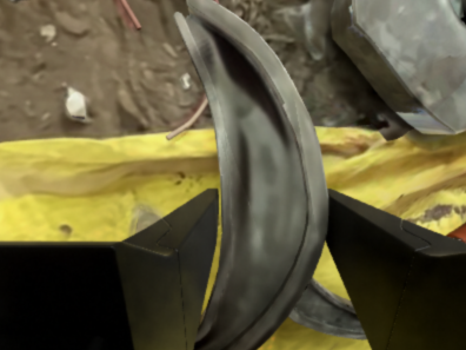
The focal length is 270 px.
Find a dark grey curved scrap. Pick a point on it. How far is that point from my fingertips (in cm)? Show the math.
Where the fingertips would meet: at (263, 201), depth ~ 10.9 cm
Dark grey curved scrap: at (240, 315), depth ~ 10.3 cm
Ahead = object depth - fingertip depth = 10.3 - 10.9 = -0.6 cm
Right of the fingertips ~ -0.9 cm
Down from the fingertips ~ 4.2 cm
Total distance = sqrt(ahead**2 + right**2 + down**2) = sqrt((-0.6)**2 + (-0.9)**2 + 4.2**2) = 4.3 cm
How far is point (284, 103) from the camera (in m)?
0.095
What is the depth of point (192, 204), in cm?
8.5
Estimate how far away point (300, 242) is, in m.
0.101
